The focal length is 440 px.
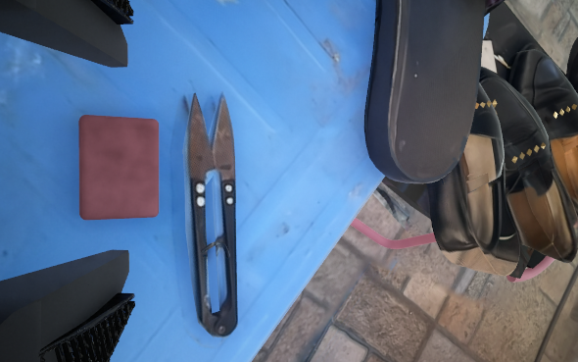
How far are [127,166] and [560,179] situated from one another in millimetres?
674

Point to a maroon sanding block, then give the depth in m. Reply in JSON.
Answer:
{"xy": [114, 142], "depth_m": 0.223}

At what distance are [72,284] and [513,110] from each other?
0.560 metres

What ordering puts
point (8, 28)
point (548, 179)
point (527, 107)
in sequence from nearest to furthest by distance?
1. point (8, 28)
2. point (527, 107)
3. point (548, 179)

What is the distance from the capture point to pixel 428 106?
0.310 m

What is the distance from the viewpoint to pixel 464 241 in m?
0.529

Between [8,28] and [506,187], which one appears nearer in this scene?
[8,28]

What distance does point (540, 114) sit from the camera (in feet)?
2.092

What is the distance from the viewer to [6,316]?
0.347 feet

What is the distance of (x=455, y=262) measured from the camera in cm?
57.0

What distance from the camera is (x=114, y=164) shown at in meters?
0.223

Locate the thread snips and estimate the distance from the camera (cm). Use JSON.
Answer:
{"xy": [202, 148], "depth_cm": 25.2}

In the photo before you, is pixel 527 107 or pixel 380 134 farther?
pixel 527 107

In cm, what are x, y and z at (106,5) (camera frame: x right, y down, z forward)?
(-6.2, -5.9, 15.0)

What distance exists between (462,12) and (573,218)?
0.436 metres

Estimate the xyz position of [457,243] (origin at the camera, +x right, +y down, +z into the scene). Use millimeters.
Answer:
(204, 76, 538)

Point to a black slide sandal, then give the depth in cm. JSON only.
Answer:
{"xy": [428, 141], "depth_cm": 31.2}

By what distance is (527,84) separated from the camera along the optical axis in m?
0.637

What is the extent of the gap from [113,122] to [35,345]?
131mm

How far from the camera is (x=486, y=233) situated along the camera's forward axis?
56.4cm
